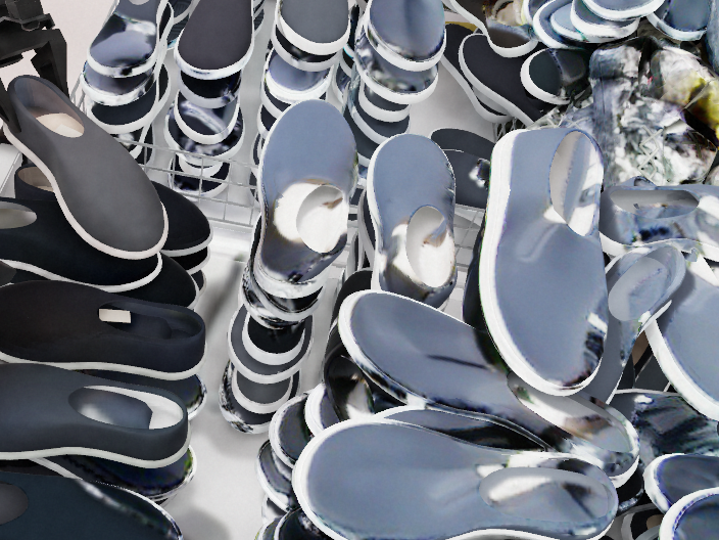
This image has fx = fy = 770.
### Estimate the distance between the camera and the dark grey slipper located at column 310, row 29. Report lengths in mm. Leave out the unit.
953

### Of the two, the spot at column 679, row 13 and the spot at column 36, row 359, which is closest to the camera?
spot at column 36, row 359

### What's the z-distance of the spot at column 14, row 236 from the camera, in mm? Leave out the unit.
809

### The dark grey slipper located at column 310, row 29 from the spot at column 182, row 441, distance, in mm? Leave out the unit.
523

